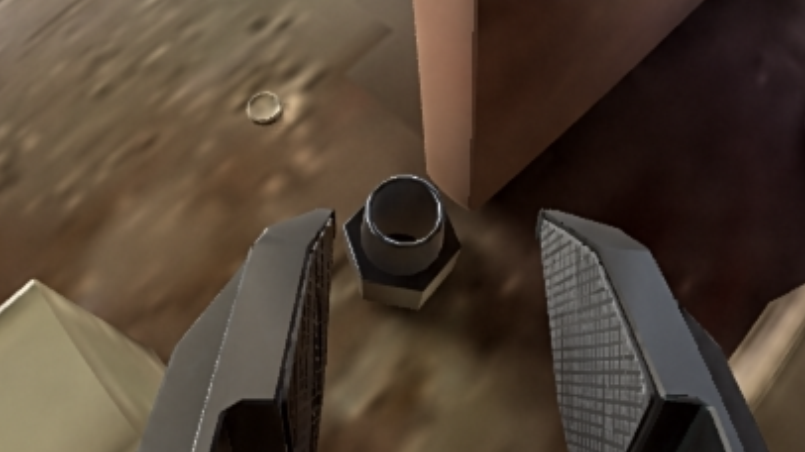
Question: What would you say the width of the dark hex fitting is?
Answer: 2.2 centimetres

Question: How far is the dark hex fitting from where the picture was taken?
Answer: 12.3 centimetres

